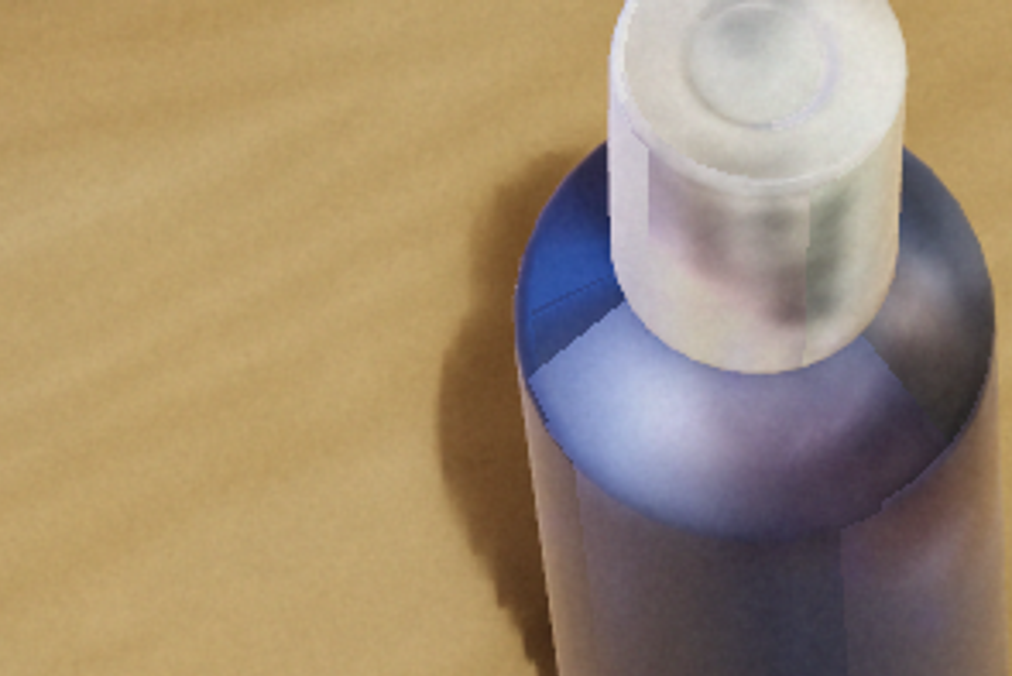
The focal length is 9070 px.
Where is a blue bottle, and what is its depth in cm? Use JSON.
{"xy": [797, 516], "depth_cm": 64.8}
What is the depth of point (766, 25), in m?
0.621
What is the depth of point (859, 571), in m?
0.658
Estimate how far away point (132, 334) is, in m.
0.731
